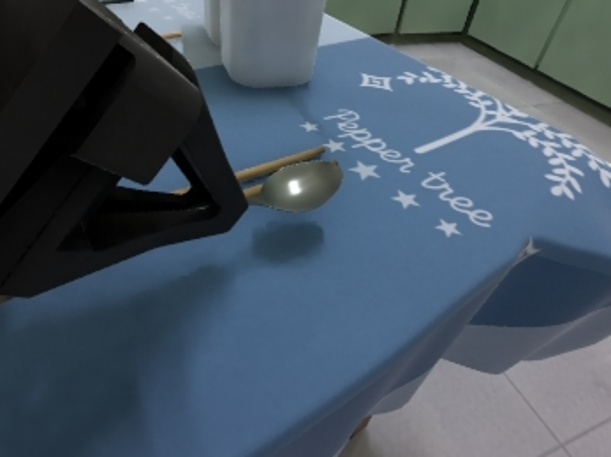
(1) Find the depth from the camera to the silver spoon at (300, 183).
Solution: It's 7.3 inches away.
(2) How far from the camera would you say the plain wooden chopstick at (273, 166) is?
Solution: Around 8.9 inches.
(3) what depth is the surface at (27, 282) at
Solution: The surface at (27, 282) sits about 3.5 inches away.
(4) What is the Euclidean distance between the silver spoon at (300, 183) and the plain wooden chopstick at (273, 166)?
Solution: They're about 1.8 inches apart.
